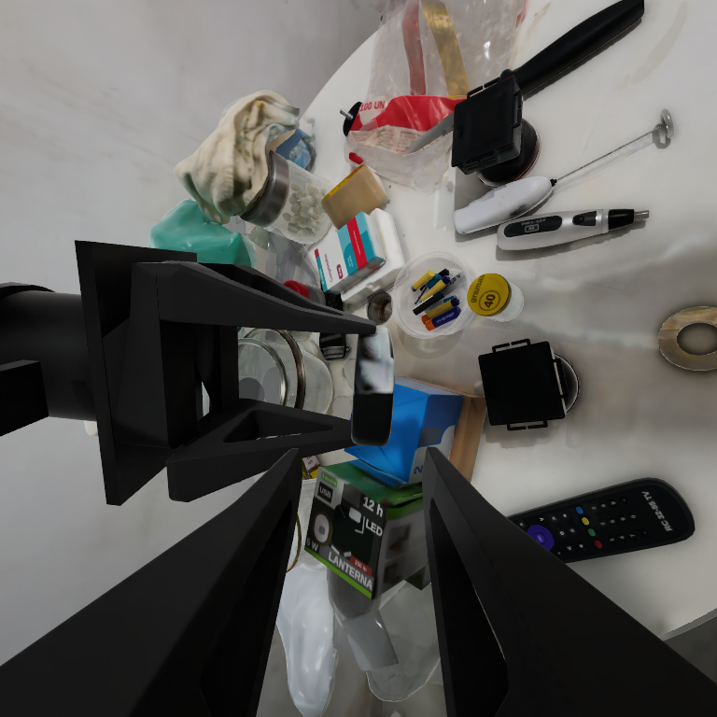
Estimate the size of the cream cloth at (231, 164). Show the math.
Actual size ~ 21.2 cm
Edge pixels: (198, 204), (286, 100)
Size in the image = sqrt((286 - 198)**2 + (204 - 100)**2) = 136 px
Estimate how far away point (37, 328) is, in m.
0.134
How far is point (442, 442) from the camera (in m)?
0.350
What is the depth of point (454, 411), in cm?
35.6
